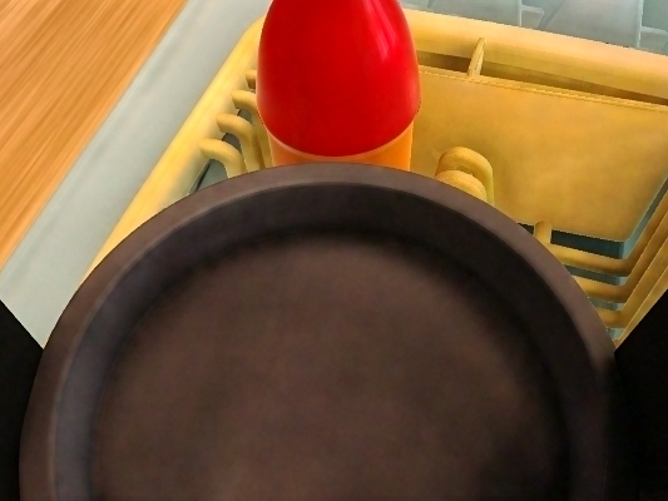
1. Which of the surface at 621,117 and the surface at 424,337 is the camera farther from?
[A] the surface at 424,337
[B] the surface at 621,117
B
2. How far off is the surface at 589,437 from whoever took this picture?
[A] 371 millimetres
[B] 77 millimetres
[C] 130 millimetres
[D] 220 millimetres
B
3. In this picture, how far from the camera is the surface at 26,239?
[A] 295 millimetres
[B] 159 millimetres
B
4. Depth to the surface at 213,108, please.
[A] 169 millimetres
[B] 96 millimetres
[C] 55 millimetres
A
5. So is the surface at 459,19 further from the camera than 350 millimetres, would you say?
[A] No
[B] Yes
A
